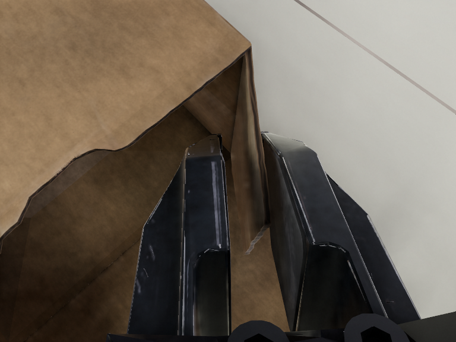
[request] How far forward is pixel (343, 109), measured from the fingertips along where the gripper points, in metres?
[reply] 0.045 m
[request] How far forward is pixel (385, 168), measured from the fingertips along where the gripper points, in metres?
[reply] 0.024 m
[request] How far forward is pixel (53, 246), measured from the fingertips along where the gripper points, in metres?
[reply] 0.007 m
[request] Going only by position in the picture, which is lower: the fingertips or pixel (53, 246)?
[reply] Pixel (53, 246)
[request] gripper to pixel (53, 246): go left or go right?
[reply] Left
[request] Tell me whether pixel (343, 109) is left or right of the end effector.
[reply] Right
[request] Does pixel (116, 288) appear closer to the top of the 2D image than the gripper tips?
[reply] No
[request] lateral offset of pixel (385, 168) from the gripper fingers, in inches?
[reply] 2.3 in right
